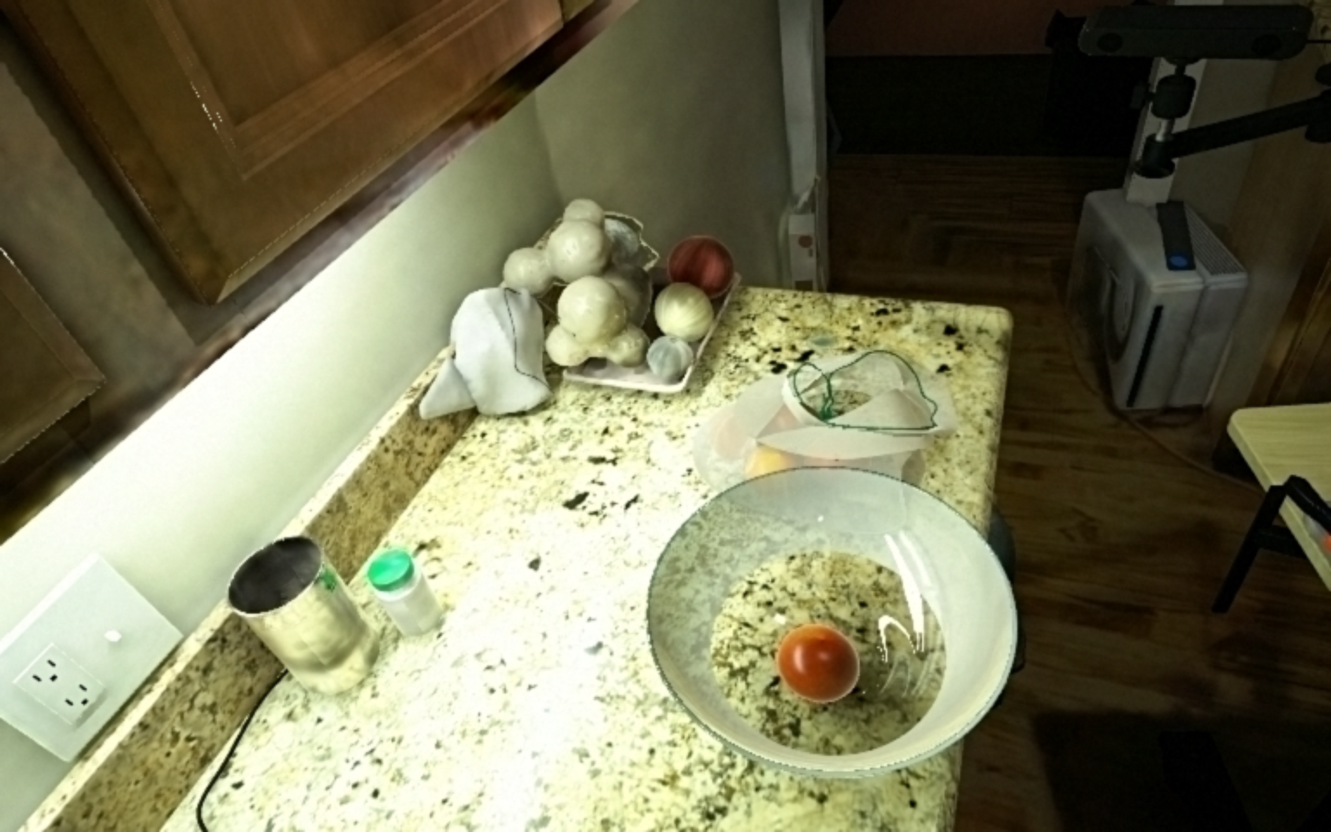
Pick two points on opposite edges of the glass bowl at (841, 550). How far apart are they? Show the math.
Actual span ≈ 29.6 cm
Edge pixels: (644, 622), (1017, 622)
Span in the image = 1017 - 644 = 373 px
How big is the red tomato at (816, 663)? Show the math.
Actual span ≈ 6.6 cm
Edge pixels: (778, 663), (859, 663)
Span in the image = 859 - 778 = 81 px
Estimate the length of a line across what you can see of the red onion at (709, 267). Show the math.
Actual span ≈ 9.3 cm
Edge pixels: (672, 251), (732, 277)
Span in the image = sqrt((732 - 672)^2 + (277 - 251)^2) = 65 px
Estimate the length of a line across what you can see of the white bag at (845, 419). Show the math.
Actual span ≈ 28.0 cm
Edge pixels: (702, 425), (956, 416)
Span in the image = sqrt((956 - 702)^2 + (425 - 416)^2) = 254 px
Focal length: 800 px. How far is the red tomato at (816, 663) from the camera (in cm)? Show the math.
Depth = focal length * actual span / span in the image = 800 * 6.6 / 81 = 65.2 cm
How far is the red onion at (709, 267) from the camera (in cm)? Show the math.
Depth = focal length * actual span / span in the image = 800 * 9.3 / 65 = 114.5 cm
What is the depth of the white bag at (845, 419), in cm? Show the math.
Depth = focal length * actual span / span in the image = 800 * 28.0 / 254 = 88.2 cm
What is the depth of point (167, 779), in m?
0.705
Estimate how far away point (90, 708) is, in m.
0.644
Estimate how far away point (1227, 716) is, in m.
1.510
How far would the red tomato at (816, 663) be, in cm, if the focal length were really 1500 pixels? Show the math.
Depth = focal length * actual span / span in the image = 1500 * 6.6 / 81 = 122.2 cm
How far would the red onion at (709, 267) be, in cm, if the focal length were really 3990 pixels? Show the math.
Depth = focal length * actual span / span in the image = 3990 * 9.3 / 65 = 570.9 cm
